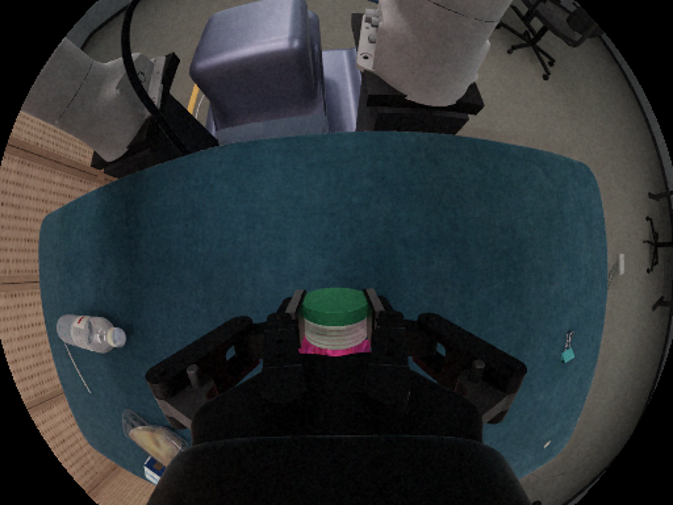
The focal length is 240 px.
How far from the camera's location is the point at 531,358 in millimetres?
262

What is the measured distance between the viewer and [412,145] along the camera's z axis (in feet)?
0.90

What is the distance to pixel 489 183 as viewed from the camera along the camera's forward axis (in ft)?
0.89

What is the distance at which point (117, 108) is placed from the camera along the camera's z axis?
195 mm

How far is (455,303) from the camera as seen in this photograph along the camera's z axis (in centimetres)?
26.7

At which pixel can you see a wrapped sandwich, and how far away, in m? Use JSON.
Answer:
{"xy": [162, 454], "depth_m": 0.237}

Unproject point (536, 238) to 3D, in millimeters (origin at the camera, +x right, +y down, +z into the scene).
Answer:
(298, -20, 267)

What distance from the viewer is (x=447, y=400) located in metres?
0.05

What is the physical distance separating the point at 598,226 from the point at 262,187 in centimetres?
61.2

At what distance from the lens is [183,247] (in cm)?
27.3

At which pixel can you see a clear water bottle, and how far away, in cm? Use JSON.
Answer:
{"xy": [87, 330], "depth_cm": 21.3}

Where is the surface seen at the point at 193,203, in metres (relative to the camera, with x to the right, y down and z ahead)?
(-0.189, -0.065, 0.274)

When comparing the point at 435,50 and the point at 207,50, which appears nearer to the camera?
the point at 435,50

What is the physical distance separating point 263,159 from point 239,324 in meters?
0.23

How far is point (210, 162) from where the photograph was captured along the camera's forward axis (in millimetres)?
275

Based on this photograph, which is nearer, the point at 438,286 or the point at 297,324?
the point at 297,324

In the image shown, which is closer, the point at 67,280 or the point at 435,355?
the point at 435,355

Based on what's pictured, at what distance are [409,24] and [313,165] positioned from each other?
20.0 centimetres

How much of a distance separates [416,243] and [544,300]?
0.24 meters
